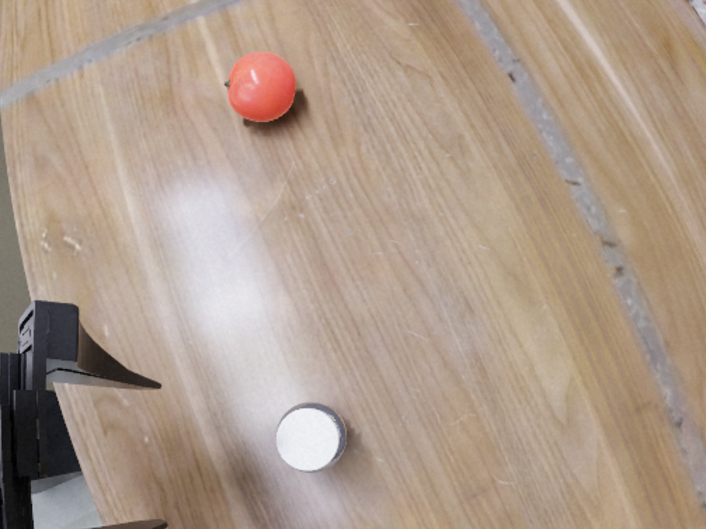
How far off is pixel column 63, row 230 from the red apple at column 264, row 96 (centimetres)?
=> 20.4 cm
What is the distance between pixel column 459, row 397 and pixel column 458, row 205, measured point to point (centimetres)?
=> 15.2 cm
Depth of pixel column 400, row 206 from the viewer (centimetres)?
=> 43.5 cm
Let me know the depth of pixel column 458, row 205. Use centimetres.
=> 43.6 cm
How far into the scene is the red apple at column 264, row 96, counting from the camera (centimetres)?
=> 40.9 cm
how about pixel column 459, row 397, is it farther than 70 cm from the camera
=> nope
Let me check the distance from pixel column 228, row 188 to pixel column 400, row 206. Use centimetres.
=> 13.9 cm
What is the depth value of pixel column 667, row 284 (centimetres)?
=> 42.1 cm
